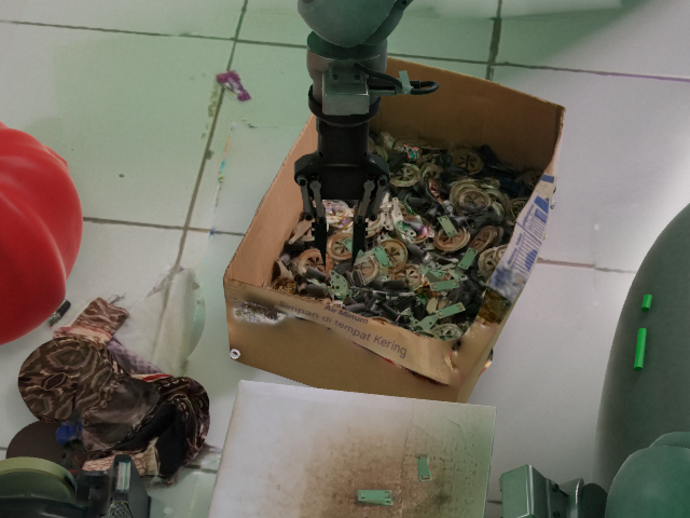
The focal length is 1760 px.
Input: How far is the flat translucent bag located at (175, 339) from where the picture was taken? Use meters. Reply in plain English.
Output: Estimated at 1.77 metres.
Input: How far is the purple sweet wrapper located at (233, 81) from where the picture was taken? Use meters. Reply in plain English.
Output: Estimated at 2.02 metres.
Input: How far is the surface at (303, 172) from where the picture was taken? Use meters. Reply in plain English.
Output: Estimated at 1.69 metres.
Input: How far is the slotted disc located at (459, 202) from where the picture was taken? Use meters. Reply in plain English.
Output: Estimated at 1.84 metres.
Input: How far is the surface at (439, 386) from where the picture was taken? Use meters. Reply in plain English.
Output: Estimated at 1.65 metres.
Input: How far is the surface at (423, 458) from where the picture was taken? Use meters. Reply in plain English.
Output: Estimated at 1.53 metres.
Input: Is the flat tapered bracket located at (335, 282) in excess of 1.4 metres from the lens? True or false?
Output: true
